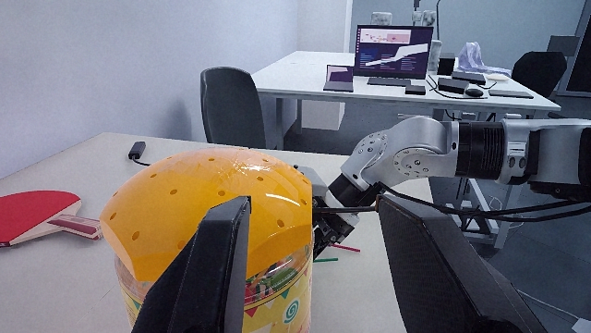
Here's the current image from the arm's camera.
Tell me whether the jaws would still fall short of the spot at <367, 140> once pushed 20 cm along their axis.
yes
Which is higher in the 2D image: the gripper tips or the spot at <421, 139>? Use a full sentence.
The spot at <421, 139> is higher in the 2D image.
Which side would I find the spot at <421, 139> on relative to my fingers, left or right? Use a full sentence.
The side of the gripper that the spot at <421, 139> is on is the right.
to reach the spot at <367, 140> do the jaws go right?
yes
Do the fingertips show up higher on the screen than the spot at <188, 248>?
Yes.
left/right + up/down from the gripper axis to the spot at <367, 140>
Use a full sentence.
To center the spot at <367, 140> on the tool axis, the gripper moves 9.4 cm to the right and 11.7 cm down.
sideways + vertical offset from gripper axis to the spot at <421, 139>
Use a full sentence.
The sideways and vertical offset from the gripper's axis to the spot at <421, 139> is 13.3 cm to the right and 8.9 cm down.
